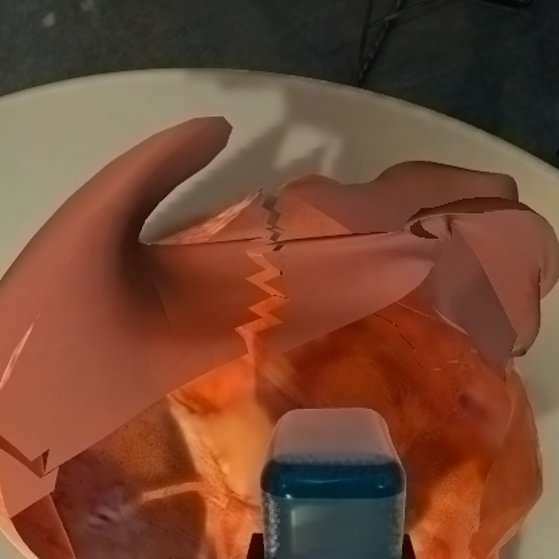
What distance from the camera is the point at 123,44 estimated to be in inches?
50.97

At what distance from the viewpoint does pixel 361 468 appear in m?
0.133

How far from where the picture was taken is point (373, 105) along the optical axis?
0.753 feet

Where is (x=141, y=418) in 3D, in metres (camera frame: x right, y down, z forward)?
(-0.059, 0.057, 0.234)

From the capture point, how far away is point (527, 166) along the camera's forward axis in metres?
0.227

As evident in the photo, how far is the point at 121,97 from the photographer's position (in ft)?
0.771

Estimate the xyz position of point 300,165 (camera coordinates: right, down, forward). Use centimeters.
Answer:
(0.8, -4.6, 23.2)

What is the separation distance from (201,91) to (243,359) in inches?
4.44

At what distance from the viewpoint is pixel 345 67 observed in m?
1.281

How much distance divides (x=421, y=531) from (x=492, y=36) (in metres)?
1.327

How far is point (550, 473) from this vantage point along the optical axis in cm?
23.3

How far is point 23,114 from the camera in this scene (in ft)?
0.779

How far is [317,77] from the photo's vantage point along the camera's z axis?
1284mm

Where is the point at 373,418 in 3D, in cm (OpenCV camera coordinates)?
(2.8, 4.2, 17.0)
